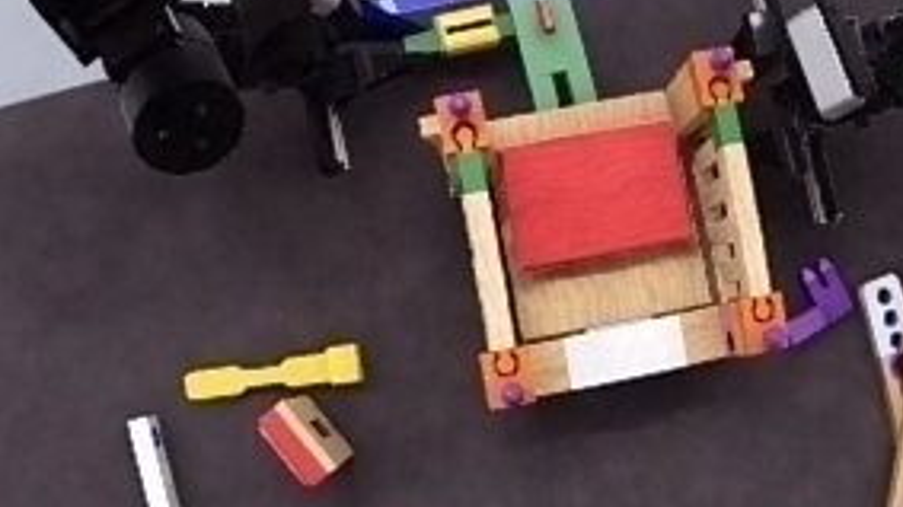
Q1. The seat seen at x=611, y=170 — how wide is it in reality? Write numbers in words.
A1. One hundred thirteen millimetres.

Q2. What is the depth value of the seat seen at x=611, y=170? Write numbers in words.
A2. Four hundred eighty millimetres.

